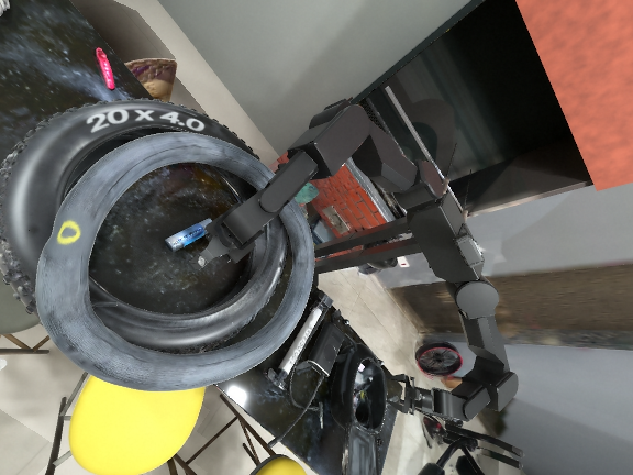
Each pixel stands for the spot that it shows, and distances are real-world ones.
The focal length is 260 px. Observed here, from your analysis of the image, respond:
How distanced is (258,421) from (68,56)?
0.968 metres

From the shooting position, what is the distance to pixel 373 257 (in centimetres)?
118.2

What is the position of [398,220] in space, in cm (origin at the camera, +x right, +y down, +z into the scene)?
(31.7, -7.0, 108.4)

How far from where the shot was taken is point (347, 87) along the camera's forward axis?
1.734m

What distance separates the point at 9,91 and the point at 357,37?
1639 millimetres

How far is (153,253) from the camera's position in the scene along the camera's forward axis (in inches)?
21.49

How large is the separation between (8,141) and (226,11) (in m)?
1.909

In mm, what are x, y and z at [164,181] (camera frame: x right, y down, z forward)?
(-384, -140, 600)

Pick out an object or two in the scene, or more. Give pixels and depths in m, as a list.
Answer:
- yellow chair (271, 463): 0.940 m
- white hand pump (285, 367): 0.664 m
- grey inner tube (55, 266): 0.312 m
- black tool bag (355, 364): 0.783 m
- black electric pump (322, 362): 0.749 m

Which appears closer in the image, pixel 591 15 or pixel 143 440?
pixel 143 440

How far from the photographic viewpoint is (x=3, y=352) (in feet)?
2.069

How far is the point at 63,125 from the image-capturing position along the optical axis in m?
0.404

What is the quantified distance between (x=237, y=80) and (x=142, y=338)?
2.198 m

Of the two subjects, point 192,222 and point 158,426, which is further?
point 158,426

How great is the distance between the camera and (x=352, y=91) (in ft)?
5.712

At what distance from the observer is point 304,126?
2045mm

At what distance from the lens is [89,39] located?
556 millimetres

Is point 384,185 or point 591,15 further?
point 591,15
